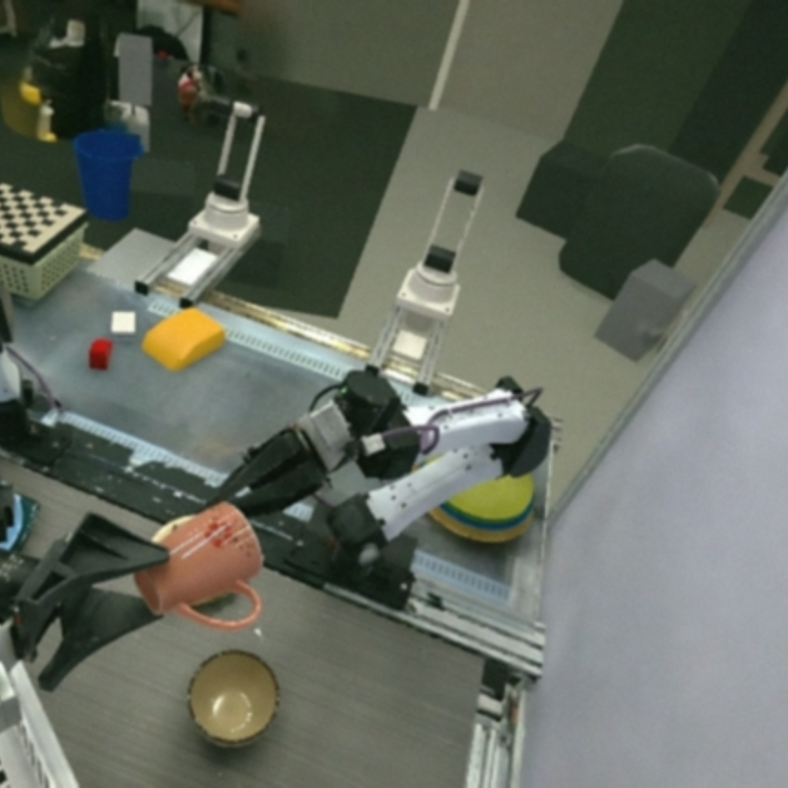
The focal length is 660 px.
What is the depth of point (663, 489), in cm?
81.0
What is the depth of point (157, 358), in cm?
130.3
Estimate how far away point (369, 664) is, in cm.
93.5
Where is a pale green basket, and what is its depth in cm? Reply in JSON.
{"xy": [28, 278], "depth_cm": 131.6}
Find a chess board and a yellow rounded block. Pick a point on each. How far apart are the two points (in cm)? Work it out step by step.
Chess board: pixel (10, 217), depth ≈ 134.1 cm
Yellow rounded block: pixel (179, 338), depth ≈ 130.5 cm
Offset across the image ≈ 42.9 cm
Depth offset = 134.1 − 130.5 = 3.6 cm
Straight-line distance = √(offset across the image² + depth offset²) = √(42.9² + 3.6²) = 43.1 cm
